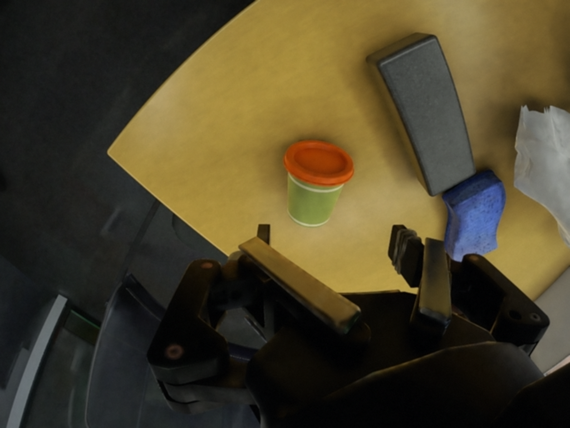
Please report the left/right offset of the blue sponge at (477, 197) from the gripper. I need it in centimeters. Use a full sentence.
To line the gripper up with the blue sponge at (477, 197), it needs to move 15.8 cm right.
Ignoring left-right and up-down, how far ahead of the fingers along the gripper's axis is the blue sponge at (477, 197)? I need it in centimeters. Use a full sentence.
The axial distance from the jaws to the blue sponge at (477, 197) is 5.6 cm.
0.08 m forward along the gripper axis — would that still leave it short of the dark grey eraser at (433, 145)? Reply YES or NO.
NO
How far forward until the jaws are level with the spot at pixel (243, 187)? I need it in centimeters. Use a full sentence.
The axial distance from the jaws to the spot at pixel (243, 187) is 7.7 cm.
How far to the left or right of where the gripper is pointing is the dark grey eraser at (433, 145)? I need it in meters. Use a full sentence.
The TCP must translate sideways to align with the dark grey eraser at (433, 145), by 0.084 m right.
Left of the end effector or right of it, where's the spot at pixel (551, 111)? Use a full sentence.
With respect to the fingers, the spot at pixel (551, 111) is located on the right.
